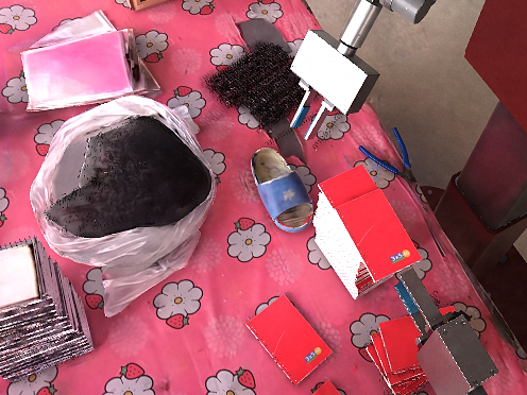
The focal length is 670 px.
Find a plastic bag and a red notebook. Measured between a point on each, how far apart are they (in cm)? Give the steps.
Plastic bag: at (143, 248), depth ~ 109.7 cm
Red notebook: at (304, 341), depth ~ 110.7 cm
Gap in the image plane ~ 30.4 cm
Depth gap = 110.7 - 109.7 = 1.0 cm
Distance = sqrt(gap in the image plane**2 + depth gap**2) = sqrt(30.4**2 + 1.0**2) = 30.4 cm
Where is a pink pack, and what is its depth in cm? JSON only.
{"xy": [137, 71], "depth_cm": 133.5}
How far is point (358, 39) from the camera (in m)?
1.139
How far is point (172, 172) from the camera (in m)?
1.160
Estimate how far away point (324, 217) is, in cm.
108.8
